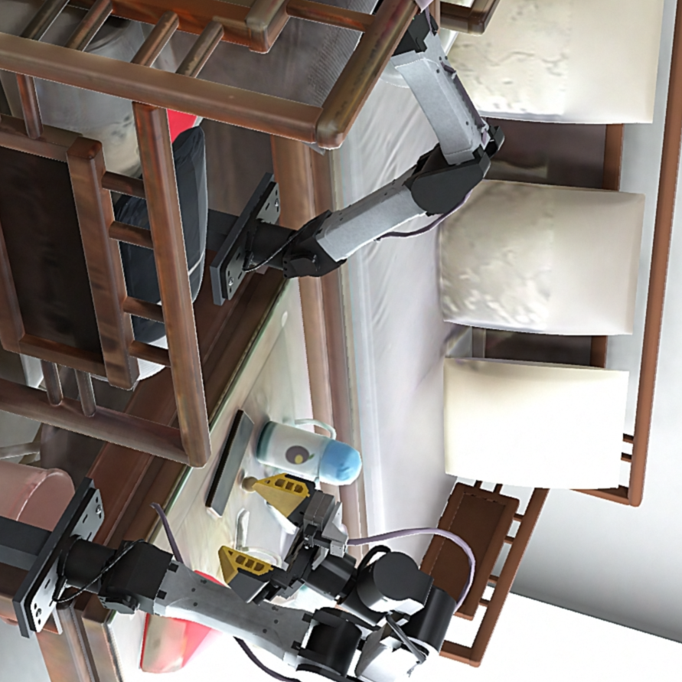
**Question:** how far apart the wooden armchair at (14, 193) and pixel (306, 338)
Roughly is fine. Spell it out.
**Answer:** One hundred eighty-eight centimetres

**Question:** how far apart the tall bottle at (295, 451) and pixel (299, 109)
Roughly is fine. Spell it out.
**Answer:** One hundred thirty-two centimetres

**Question:** how far apart pixel (445, 86) and pixel (307, 296)
Roughly is fine. Spell it out.
**Answer:** One hundred thirty-three centimetres

**Question:** how far apart pixel (620, 156) and pixel (132, 31)
Roughly is fine. Spell it out.
**Answer:** Two hundred twenty-four centimetres

**Question:** How much more distant from the viewpoint is the tall bottle at (295, 451) than pixel (132, 31)? Roughly is fine. Spell it out.
**Answer:** One hundred seven centimetres

**Question:** Tell me the distance between the camera and pixel (242, 409). Roughly is fine. Spell it out.
**Answer:** Three hundred fourteen centimetres

**Question:** camera to the wooden armchair at (14, 193) distance pls
Roughly is fine. Spell it out.
**Answer:** Two hundred twenty-four centimetres

